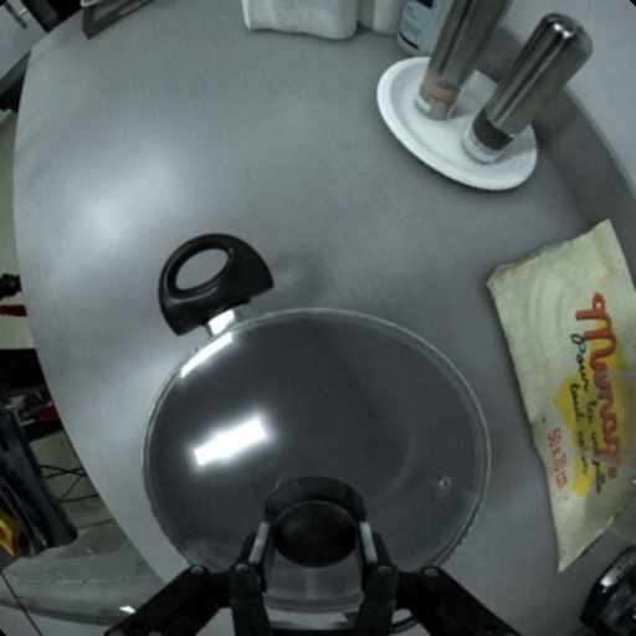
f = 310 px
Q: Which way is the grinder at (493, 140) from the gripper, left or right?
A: Pretty sure it's right.
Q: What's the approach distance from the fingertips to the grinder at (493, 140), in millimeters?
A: 101 mm forward.
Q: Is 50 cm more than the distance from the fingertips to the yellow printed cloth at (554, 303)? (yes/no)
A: yes
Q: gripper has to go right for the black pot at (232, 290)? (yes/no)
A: no
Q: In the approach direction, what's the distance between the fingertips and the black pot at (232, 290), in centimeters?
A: That'd be 4.5 cm.
